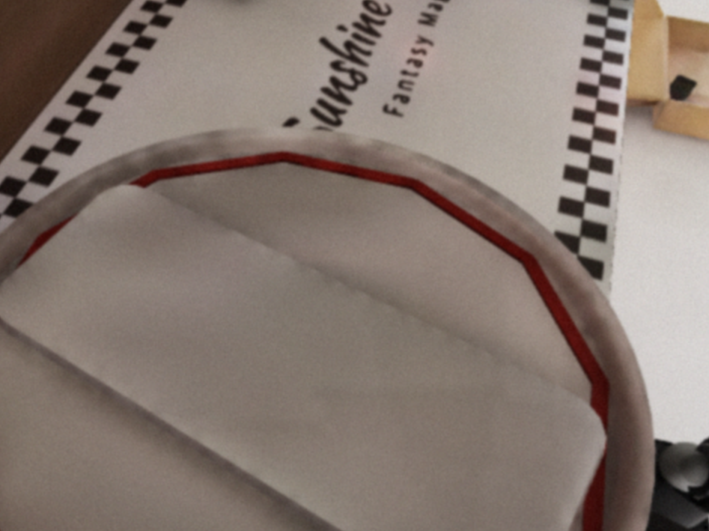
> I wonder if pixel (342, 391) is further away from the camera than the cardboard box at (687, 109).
No
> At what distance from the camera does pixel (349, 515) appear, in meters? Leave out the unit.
0.063
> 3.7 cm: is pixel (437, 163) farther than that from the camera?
Yes
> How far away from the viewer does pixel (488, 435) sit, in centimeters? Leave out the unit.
6.9
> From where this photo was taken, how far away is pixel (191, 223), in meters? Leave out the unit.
0.082
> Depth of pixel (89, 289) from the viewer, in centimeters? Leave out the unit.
7.5
